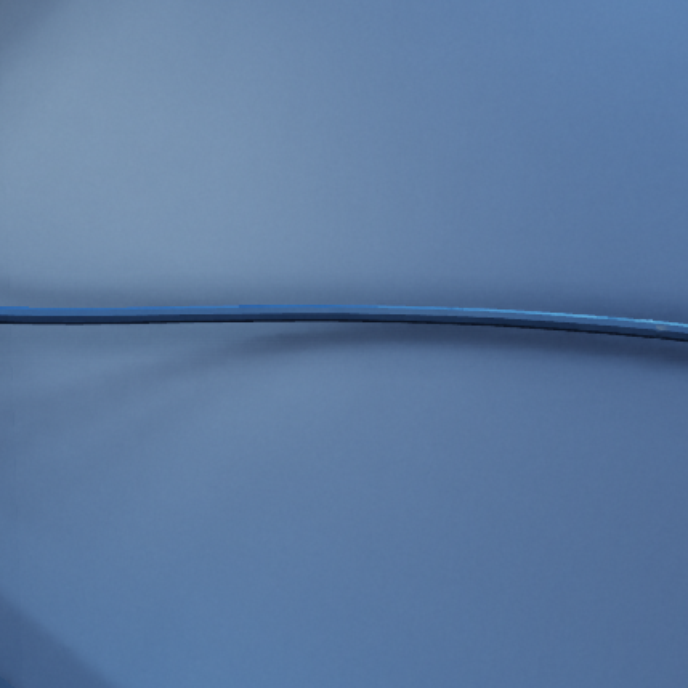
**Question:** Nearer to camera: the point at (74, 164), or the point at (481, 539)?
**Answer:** Of the two, the point at (74, 164) and the point at (481, 539), the one nearest the camera is the point at (481, 539).

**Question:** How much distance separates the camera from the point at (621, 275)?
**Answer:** The point at (621, 275) is at a depth of 23.8 cm.

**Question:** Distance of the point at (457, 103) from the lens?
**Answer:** The distance from the camera to the point at (457, 103) is 25.4 cm.

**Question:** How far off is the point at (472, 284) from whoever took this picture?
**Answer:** Relative to the camera, the point at (472, 284) sits at a depth of 24.3 cm.

